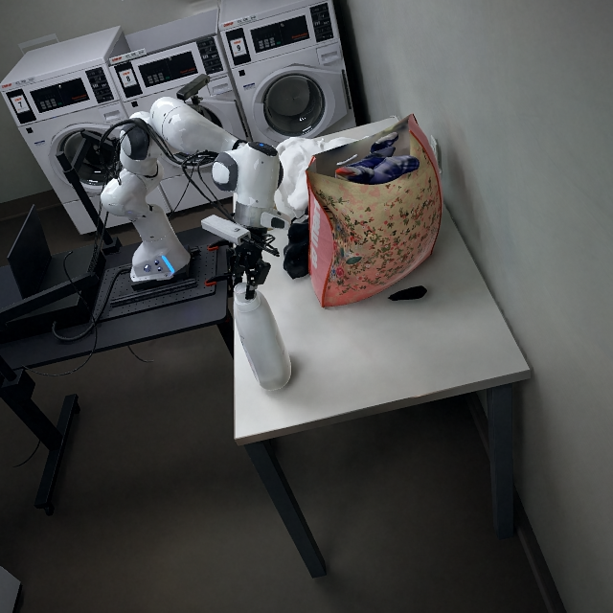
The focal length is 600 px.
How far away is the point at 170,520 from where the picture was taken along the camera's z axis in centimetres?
245.6

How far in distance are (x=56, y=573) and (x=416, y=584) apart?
4.686 feet

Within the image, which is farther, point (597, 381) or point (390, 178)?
point (390, 178)

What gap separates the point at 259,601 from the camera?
2.125m

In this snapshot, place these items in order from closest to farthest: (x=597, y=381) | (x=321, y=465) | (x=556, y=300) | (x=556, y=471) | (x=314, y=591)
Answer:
(x=597, y=381) < (x=556, y=300) < (x=556, y=471) < (x=314, y=591) < (x=321, y=465)

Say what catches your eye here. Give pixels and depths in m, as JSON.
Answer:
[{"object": "white detergent jug", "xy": [265, 351], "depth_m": 1.480}]

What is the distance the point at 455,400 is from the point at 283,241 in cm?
106.2

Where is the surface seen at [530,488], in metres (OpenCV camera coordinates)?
(0.685, 0.556, 1.828)

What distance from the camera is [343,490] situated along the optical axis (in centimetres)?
237.0

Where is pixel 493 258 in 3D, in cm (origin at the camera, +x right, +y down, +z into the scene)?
(49.7, -12.8, 158.5)

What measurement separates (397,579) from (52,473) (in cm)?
158.1

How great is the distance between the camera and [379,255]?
161.7cm

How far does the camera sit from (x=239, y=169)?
4.375 feet

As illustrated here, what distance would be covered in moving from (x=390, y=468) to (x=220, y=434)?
31.61 inches

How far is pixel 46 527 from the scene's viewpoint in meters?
2.575

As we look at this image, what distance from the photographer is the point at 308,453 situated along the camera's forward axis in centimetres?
253.8

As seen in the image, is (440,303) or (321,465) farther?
(321,465)

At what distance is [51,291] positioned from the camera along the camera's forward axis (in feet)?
5.128
